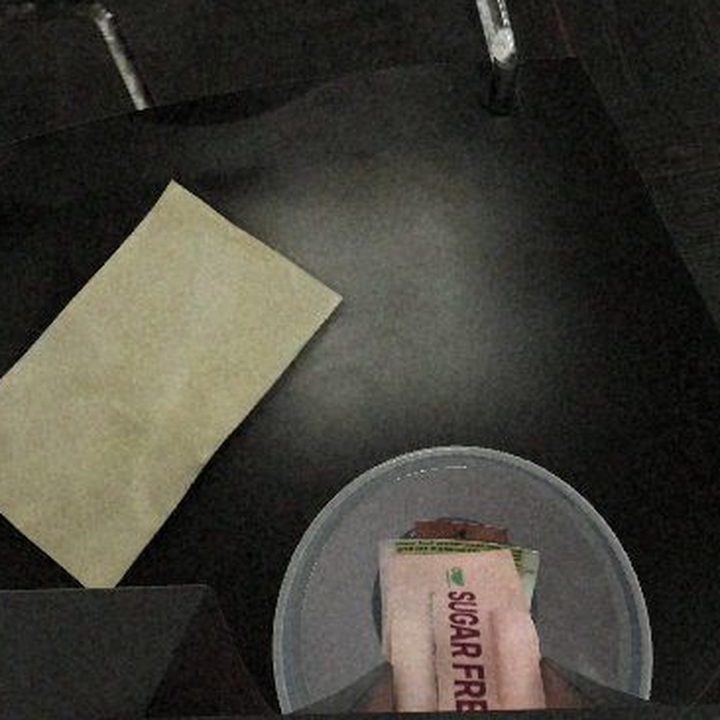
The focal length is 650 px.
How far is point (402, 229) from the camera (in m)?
0.317
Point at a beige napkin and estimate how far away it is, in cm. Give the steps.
Pixel: (160, 368)
Edge pixels: (17, 526), (261, 242)
Apparent size = √((261 - 17)² + (526 - 242)²) = 374 px
True size ≈ 16.4 cm
Depth = focal length · true size / apparent size = 650 · 16.4 / 374 = 28.5 cm
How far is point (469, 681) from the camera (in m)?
0.148
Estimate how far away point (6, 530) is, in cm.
28.1
